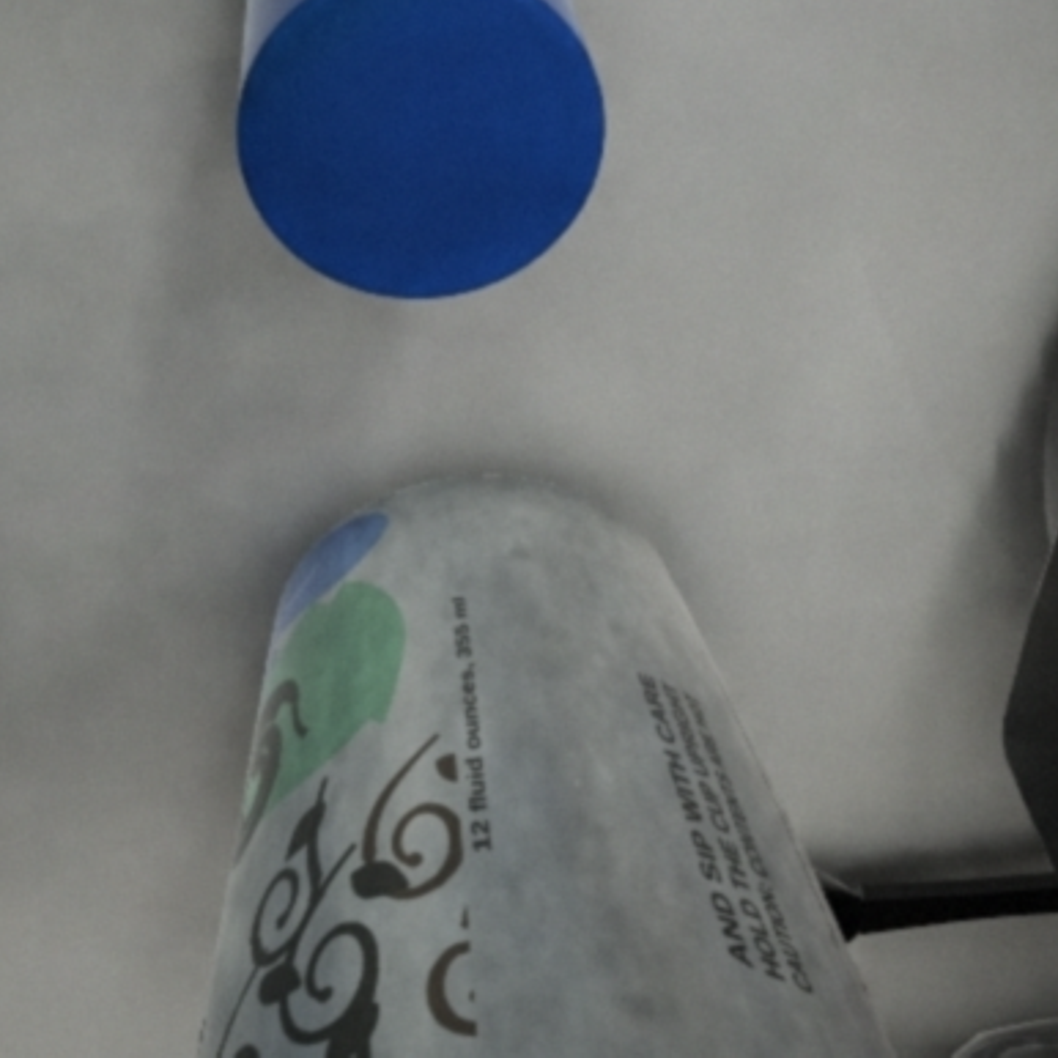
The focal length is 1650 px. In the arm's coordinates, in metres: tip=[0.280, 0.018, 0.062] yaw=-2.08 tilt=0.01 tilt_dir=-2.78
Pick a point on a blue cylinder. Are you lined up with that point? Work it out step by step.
Blue cylinder: at (412, 116)
Going straight down, the gripper lands at: (399, 167)
Offset right in the picture ~ 0.001 m
Offset up in the picture ~ 0.005 m
Picture right, in the arm's axes = (cos(yaw), sin(yaw)) = (cos(-2.08), sin(-2.08)) = (-0.487, -0.873)
Picture up, in the arm's axes = (-sin(yaw), cos(yaw)) = (0.873, -0.487)
Move = offset right * picture right + offset up * picture up = 0.001 * (-0.487, -0.873) + 0.005 * (0.873, -0.487) = (0.004, -0.003) m
Target = tip + move = (0.280, 0.018) + (0.004, -0.003) = (0.284, 0.015) m
Distance to move = sqrt(0.004**2 + (-0.003)**2) = 0.005 m
Lined up (within 0.02 m)? 0.005 < 0.02, so yes
